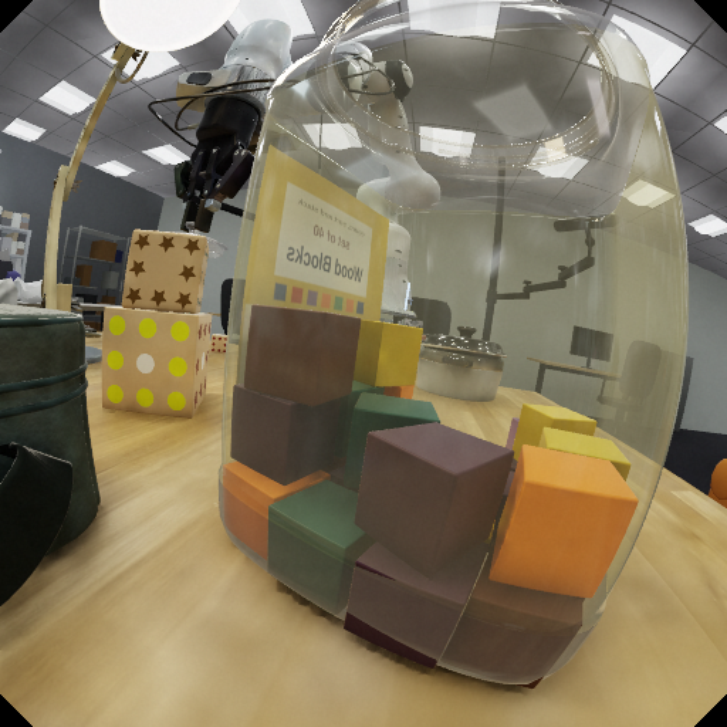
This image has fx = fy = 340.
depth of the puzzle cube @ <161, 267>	19.1 centimetres.
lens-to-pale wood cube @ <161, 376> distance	19.8 centimetres.
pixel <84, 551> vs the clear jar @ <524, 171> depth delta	2.3 centimetres.
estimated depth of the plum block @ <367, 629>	6.3 centimetres.
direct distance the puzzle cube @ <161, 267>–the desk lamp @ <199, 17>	35.3 centimetres.
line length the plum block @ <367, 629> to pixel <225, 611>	3.8 centimetres.
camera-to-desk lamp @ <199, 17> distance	21.4 centimetres.
